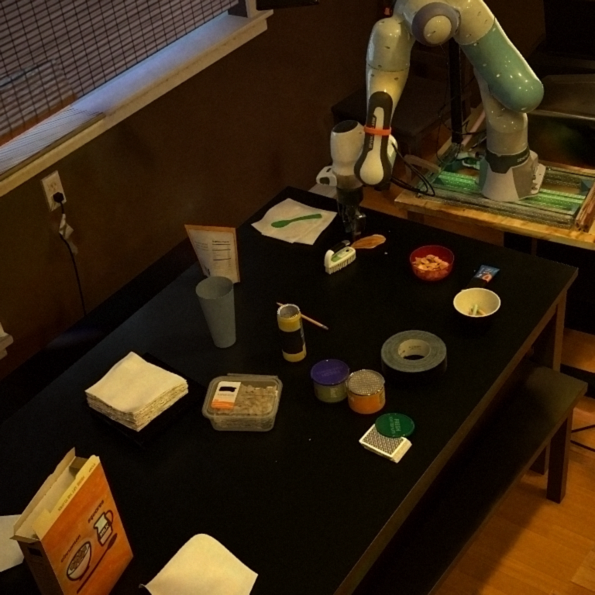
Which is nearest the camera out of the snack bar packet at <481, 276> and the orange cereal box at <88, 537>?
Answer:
The orange cereal box.
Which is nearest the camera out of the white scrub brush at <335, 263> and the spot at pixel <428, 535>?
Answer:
The spot at pixel <428, 535>.
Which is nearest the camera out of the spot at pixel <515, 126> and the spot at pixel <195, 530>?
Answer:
The spot at pixel <195, 530>.
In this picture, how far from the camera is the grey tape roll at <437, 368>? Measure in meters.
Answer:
2.27 metres.
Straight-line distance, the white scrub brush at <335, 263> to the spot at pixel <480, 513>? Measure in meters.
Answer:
0.77 metres.
